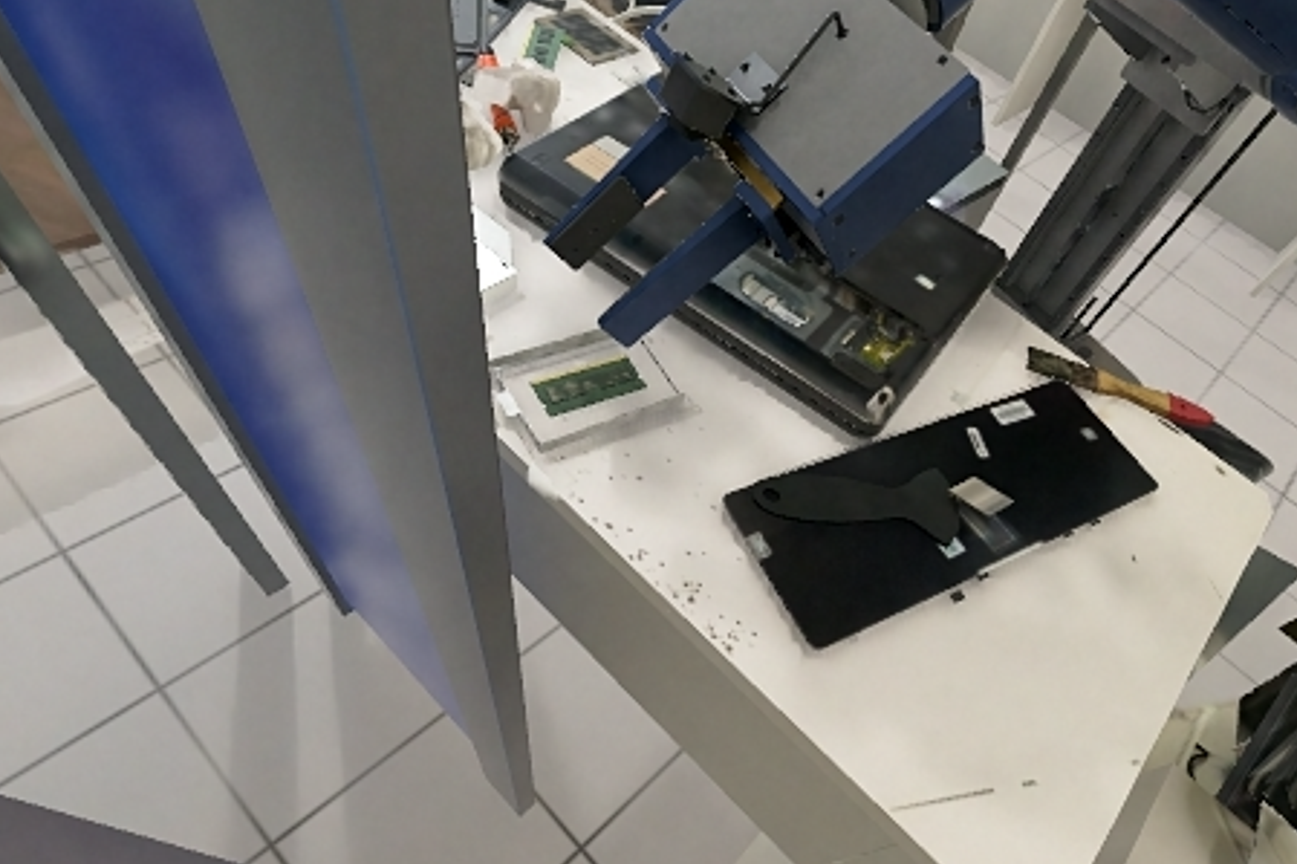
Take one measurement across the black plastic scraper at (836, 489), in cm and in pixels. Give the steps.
Physical span ≈ 12.1 cm
Opposite edges: (765, 477), (958, 511)
Span in pixels = √((958 − 765)² + (511 − 477)²) = 196 px
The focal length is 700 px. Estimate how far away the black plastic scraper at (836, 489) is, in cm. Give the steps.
Distance = focal length × physical span / span in pixels = 700 × 12.1 / 196 = 43.2 cm
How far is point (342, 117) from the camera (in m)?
0.172
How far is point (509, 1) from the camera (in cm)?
61.6
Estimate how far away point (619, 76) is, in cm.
60.7
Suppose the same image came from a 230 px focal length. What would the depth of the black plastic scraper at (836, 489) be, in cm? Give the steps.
Distance = focal length × physical span / span in pixels = 230 × 12.1 / 196 = 14.2 cm
